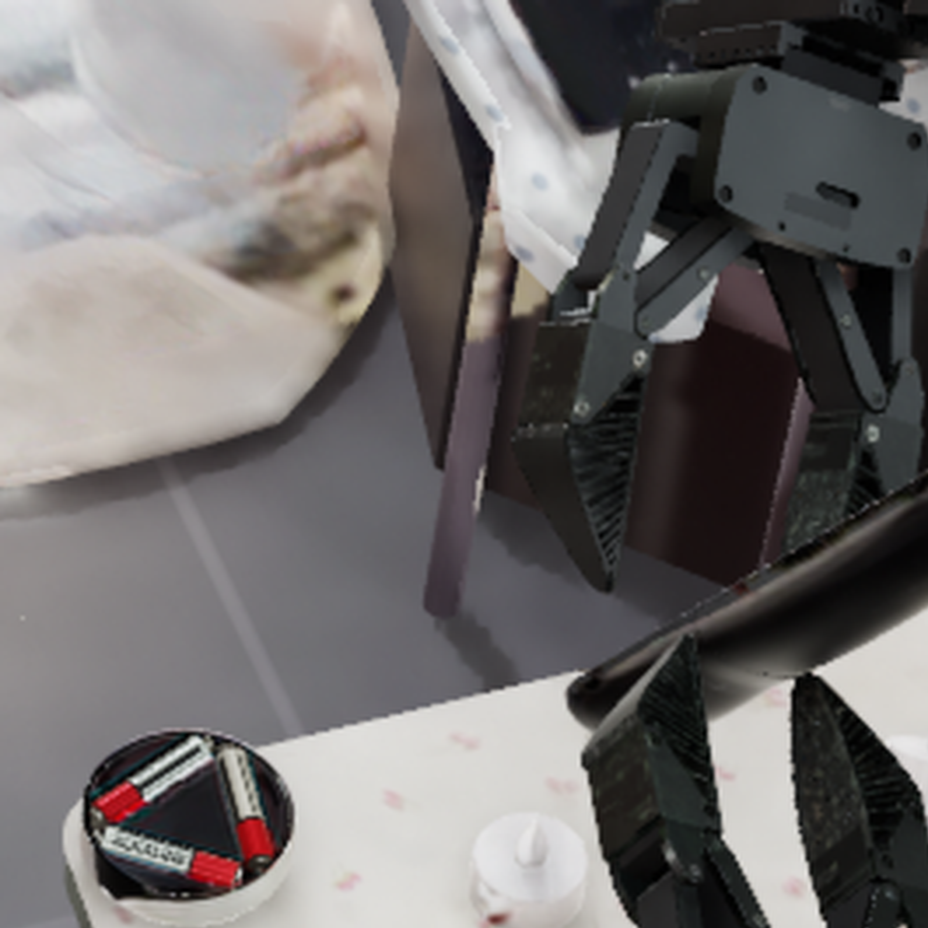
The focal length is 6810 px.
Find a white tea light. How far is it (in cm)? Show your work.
Location: (544, 859)
Opposite edges: (469, 873), (587, 873)
Apparent span = 587 - 469 = 118 px
True span ~ 3.7 cm
Depth = focal length * true span / apparent span = 6810 * 3.7 / 118 = 213.5 cm
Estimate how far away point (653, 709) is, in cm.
195.7
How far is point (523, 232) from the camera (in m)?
2.908
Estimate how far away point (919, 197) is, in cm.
206.1
